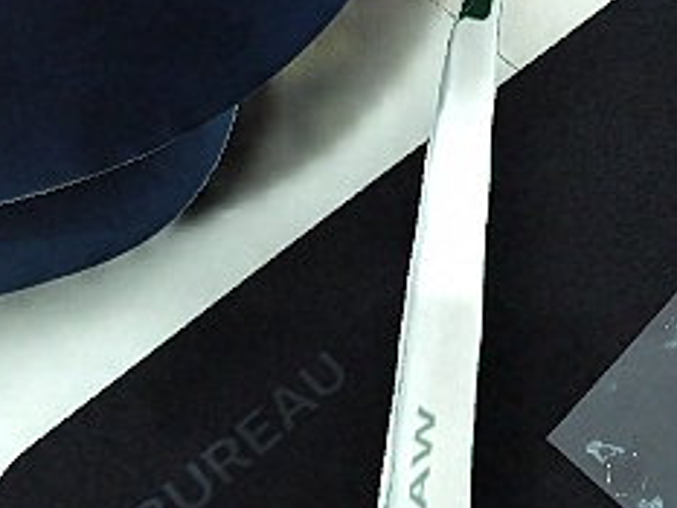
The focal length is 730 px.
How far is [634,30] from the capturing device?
0.535 ft

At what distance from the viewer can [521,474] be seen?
122 mm

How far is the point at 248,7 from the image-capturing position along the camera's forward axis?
0.113 meters

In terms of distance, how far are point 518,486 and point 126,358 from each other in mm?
78

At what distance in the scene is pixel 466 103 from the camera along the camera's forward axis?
0.441 ft

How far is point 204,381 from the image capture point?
14.2 cm

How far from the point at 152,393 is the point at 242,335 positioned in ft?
0.060

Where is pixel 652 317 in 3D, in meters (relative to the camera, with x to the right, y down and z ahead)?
(0.060, 0.012, 0.130)

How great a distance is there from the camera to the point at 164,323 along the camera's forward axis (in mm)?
153

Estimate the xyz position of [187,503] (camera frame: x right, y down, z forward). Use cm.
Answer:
(-2.4, 4.3, 13.2)

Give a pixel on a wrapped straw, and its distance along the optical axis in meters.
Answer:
(440,320), 0.114 meters

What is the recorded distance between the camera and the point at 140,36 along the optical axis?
4.35 inches

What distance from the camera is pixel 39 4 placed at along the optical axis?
0.344 feet
